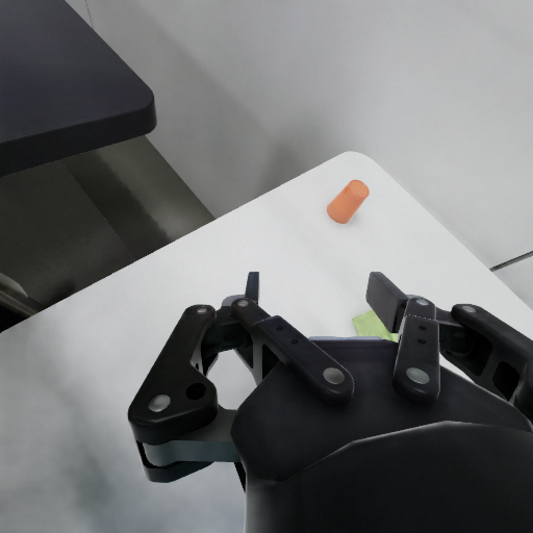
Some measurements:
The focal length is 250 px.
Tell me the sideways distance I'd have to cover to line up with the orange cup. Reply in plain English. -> It's 8.1 centimeters to the right.
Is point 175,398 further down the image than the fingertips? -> Yes.
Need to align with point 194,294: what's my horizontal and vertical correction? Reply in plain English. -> Move 10.7 centimeters to the left and 5.8 centimeters down to align with point 194,294.
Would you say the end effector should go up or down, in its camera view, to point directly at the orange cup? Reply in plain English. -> Shift up.
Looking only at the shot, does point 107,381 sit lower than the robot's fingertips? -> Yes.
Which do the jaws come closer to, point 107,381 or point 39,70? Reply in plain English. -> It's point 107,381 that's closer.
